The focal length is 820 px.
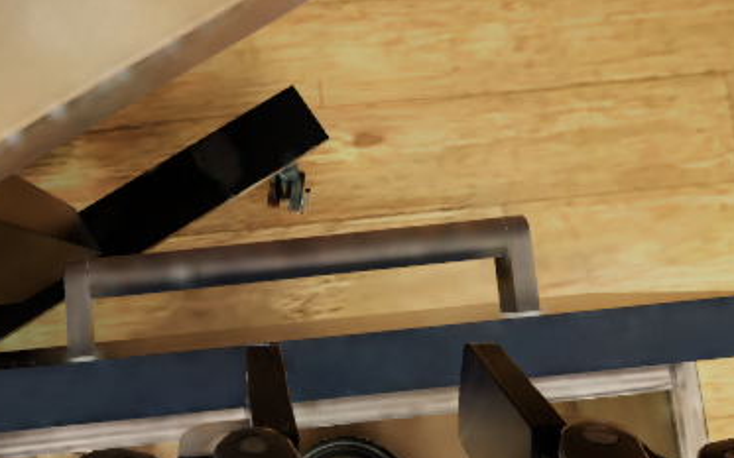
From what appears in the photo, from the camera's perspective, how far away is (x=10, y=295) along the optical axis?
0.724 metres

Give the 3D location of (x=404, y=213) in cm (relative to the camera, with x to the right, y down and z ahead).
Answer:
(4.1, -2.0, 100.8)

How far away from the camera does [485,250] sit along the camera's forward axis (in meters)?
0.310

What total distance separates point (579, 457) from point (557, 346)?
0.156 meters

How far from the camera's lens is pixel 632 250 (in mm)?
1048

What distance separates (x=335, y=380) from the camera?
10.45 inches

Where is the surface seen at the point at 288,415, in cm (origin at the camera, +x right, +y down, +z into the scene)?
(-1.3, 3.0, 13.6)

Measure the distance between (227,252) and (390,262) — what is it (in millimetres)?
60

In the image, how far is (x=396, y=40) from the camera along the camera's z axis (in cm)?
102.4

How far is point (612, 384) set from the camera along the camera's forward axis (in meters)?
0.305

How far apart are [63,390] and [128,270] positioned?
51 millimetres

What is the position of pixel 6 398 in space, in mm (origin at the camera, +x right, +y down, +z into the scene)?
(-114, 53, 250)

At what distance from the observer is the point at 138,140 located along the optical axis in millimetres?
964

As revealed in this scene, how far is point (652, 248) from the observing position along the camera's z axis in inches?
41.41

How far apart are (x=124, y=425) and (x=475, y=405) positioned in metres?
0.157

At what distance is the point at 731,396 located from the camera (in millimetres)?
1051

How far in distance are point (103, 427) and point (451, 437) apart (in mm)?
166
